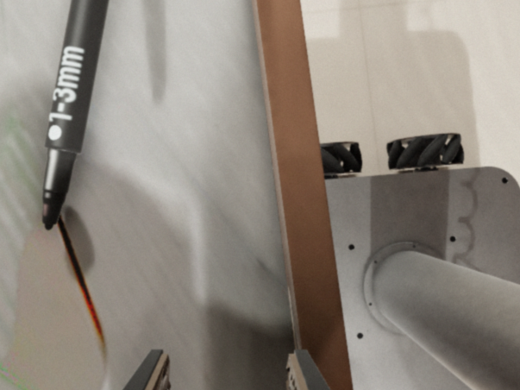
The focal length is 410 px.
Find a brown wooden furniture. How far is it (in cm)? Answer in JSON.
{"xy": [304, 287], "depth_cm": 16.8}
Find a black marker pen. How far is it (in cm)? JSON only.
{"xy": [71, 110], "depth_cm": 17.7}
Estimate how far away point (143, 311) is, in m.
0.187
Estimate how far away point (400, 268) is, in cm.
77.6
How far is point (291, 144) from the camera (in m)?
0.171
